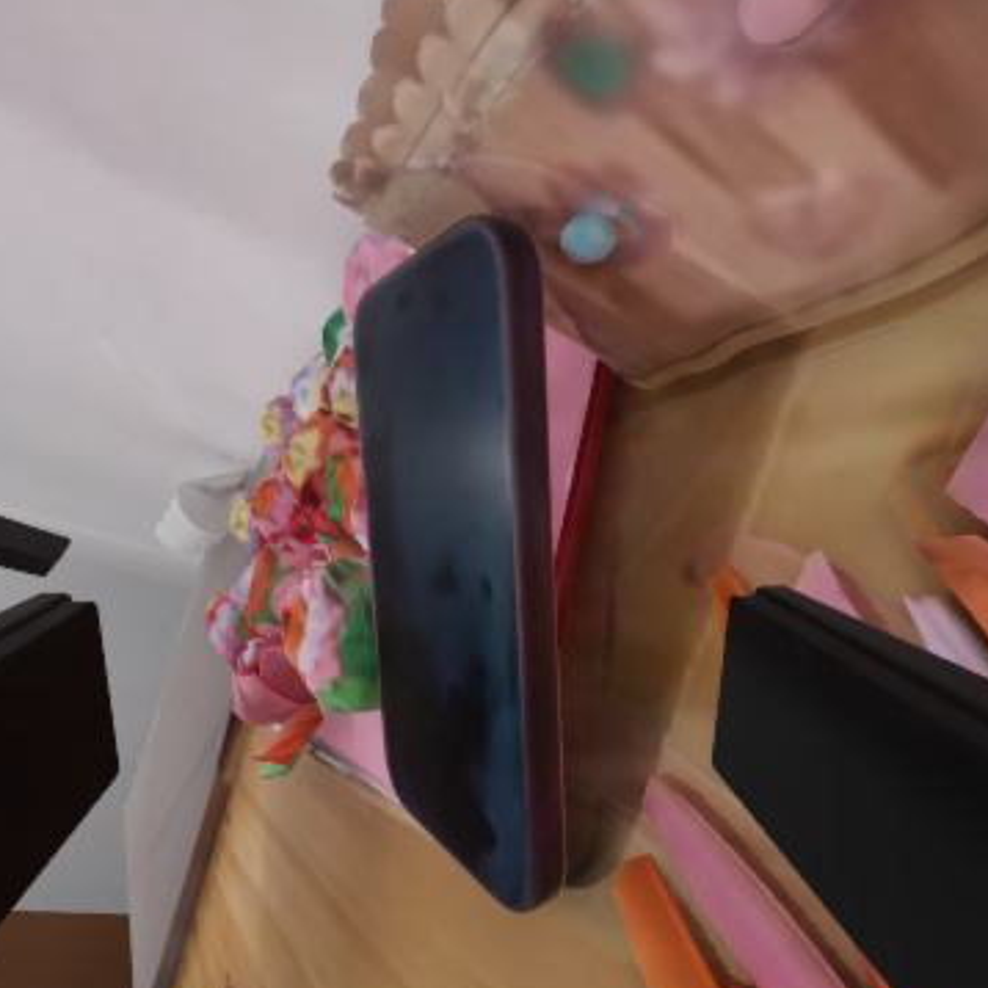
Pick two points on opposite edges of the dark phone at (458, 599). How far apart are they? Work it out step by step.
Physical size ≈ 14.9 cm
Edges: (444, 229), (470, 874)
Size in pixels = √((470 - 444)² + (874 - 229)²) = 646 px
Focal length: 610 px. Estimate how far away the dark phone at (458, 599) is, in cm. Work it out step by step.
Distance from the camera = focal length · physical size / size in pixels = 610 · 14.9 / 646 = 14.1 cm
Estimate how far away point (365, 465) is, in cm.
17.9
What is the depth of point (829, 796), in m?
0.054
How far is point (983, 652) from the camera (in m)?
0.090
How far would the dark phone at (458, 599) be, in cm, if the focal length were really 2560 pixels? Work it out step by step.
Distance from the camera = focal length · physical size / size in pixels = 2560 · 14.9 / 646 = 59.0 cm
